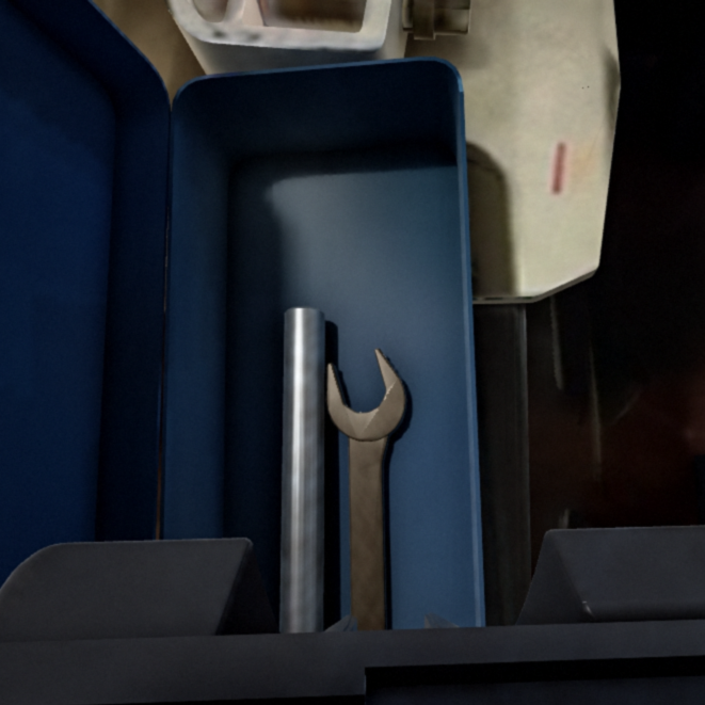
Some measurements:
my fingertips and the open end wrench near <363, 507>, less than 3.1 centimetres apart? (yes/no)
No.
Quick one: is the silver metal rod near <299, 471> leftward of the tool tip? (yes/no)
Yes.
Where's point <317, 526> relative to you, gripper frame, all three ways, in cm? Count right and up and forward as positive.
-2.2, 0.5, 3.6
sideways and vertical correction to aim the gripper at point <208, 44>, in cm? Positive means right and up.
-5.5, 13.8
